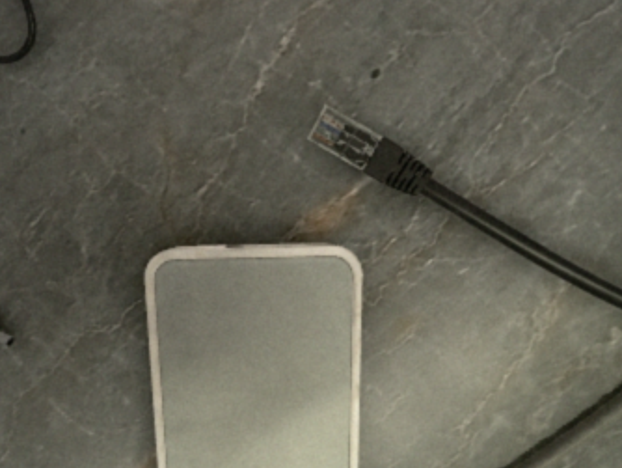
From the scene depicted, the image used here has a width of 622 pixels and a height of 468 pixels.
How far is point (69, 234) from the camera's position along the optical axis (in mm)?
152

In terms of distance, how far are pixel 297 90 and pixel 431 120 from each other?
0.05 metres

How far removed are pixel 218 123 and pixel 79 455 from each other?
0.447 feet

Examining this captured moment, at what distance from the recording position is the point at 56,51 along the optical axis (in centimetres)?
15.1

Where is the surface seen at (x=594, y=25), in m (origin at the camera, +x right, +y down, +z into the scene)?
(0.093, -0.067, 0.177)

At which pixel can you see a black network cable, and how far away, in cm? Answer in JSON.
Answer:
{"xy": [343, 138], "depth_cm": 15.4}

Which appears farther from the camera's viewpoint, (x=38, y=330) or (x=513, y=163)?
(x=513, y=163)

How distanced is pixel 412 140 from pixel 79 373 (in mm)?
149

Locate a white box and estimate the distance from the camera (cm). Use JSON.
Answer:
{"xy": [267, 412], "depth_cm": 14.1}

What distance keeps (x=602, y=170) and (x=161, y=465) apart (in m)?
0.19

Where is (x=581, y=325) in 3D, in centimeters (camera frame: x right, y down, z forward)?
(10.1, 3.7, 18.0)

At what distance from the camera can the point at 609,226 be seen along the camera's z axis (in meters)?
0.18

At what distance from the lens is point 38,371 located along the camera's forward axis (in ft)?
0.49

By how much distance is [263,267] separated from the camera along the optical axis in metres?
0.14

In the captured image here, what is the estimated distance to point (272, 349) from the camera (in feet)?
0.46

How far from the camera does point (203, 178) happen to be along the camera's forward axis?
0.16 meters

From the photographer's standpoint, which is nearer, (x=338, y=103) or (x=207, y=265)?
(x=207, y=265)

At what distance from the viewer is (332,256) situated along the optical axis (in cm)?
14.3
